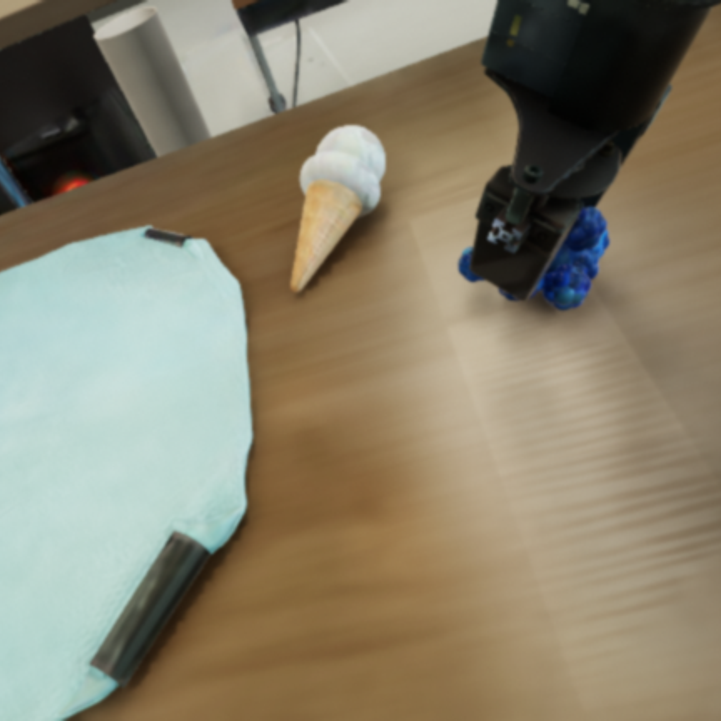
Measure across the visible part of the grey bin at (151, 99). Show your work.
Real size ≈ 14.3 cm
Edge pixels: (125, 97), (183, 68)
Apparent size = √((183 - 125)² + (97 - 68)²) = 65 px
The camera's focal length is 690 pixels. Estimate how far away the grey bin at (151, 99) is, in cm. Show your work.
Distance = focal length × real size / apparent size = 690 × 14.3 / 65 = 151.8 cm
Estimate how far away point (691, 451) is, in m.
0.22
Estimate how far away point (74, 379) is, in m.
0.35
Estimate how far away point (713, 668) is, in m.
0.17
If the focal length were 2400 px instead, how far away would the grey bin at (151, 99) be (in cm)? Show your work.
Distance = focal length × real size / apparent size = 2400 × 14.3 / 65 = 528.0 cm
